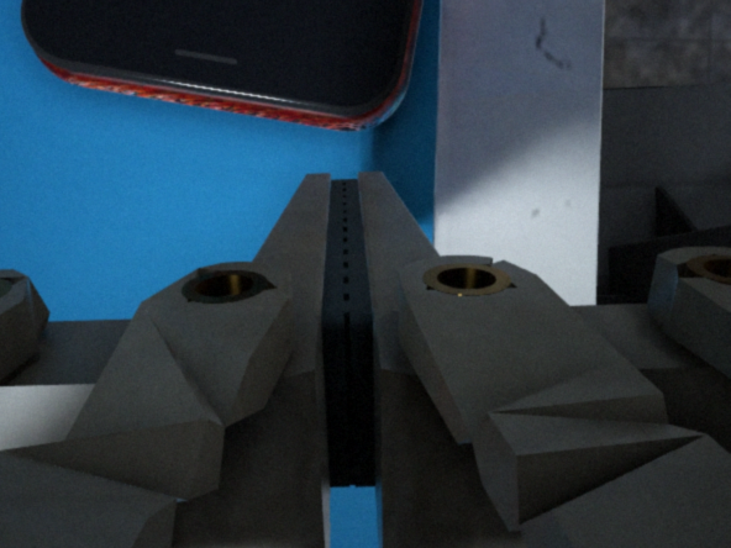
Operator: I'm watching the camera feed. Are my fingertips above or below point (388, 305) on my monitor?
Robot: Above
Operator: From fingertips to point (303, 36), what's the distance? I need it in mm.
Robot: 40
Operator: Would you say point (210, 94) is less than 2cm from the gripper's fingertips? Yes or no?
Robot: No
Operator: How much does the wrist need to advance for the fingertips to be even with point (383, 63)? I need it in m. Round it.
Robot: 0.02
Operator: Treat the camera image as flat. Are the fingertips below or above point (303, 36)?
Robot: Below
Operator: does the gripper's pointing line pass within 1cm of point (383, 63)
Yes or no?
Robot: No
